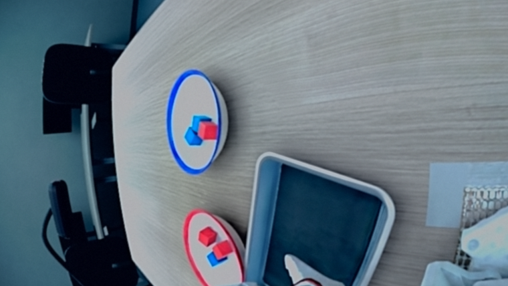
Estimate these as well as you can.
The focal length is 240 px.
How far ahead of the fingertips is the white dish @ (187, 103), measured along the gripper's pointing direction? Approximately 6.7 inches.
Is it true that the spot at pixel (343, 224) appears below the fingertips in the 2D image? No.
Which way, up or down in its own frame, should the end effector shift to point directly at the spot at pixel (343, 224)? Up.
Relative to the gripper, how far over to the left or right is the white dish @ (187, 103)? 4.2 inches left.
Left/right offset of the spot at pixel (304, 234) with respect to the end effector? 1.7 inches right.
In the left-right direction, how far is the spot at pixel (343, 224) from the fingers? 2.8 inches right.
